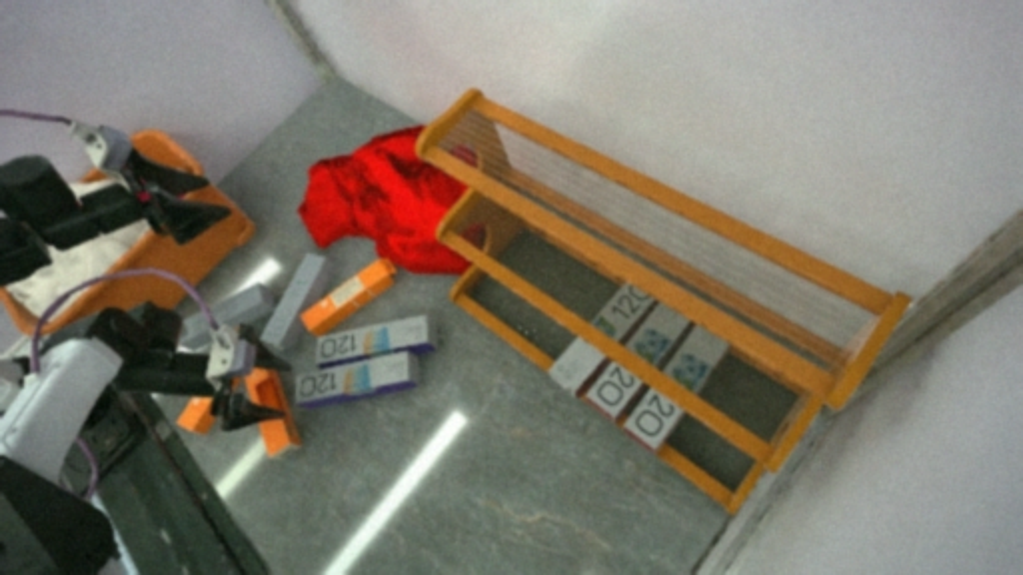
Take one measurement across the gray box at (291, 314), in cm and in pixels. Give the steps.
Real size ≈ 17.0 cm
Edge pixels: (274, 347), (324, 257)
Size in pixels = √((324 − 274)² + (347 − 257)²) = 103 px
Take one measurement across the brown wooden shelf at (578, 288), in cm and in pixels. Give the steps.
Real size ≈ 49.3 cm
Edge pixels: (439, 222), (821, 405)
Size in pixels = √((821 − 439)² + (405 − 222)²) = 424 px
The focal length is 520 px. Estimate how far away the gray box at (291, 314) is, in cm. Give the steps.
Distance = focal length × real size ÷ size in pixels = 520 × 17.0 ÷ 103 = 85.8 cm
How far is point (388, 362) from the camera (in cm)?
78.9
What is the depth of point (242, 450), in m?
0.831
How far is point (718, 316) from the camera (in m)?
0.442
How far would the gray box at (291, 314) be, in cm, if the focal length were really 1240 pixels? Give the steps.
Distance = focal length × real size ÷ size in pixels = 1240 × 17.0 ÷ 103 = 204.7 cm
